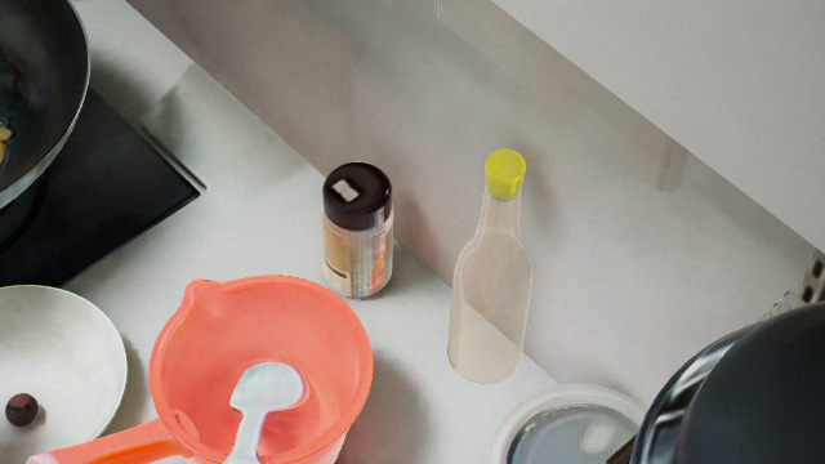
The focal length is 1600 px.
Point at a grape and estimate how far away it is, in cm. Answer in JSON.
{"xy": [21, 407], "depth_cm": 124.9}
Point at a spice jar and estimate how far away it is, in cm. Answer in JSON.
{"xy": [353, 259], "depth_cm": 130.8}
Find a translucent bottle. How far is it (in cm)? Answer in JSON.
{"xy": [485, 324], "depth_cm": 123.3}
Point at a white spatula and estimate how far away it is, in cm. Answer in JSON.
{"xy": [258, 401], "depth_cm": 126.6}
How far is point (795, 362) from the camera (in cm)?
71.4
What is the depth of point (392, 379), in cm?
130.7
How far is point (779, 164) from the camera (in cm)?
44.4
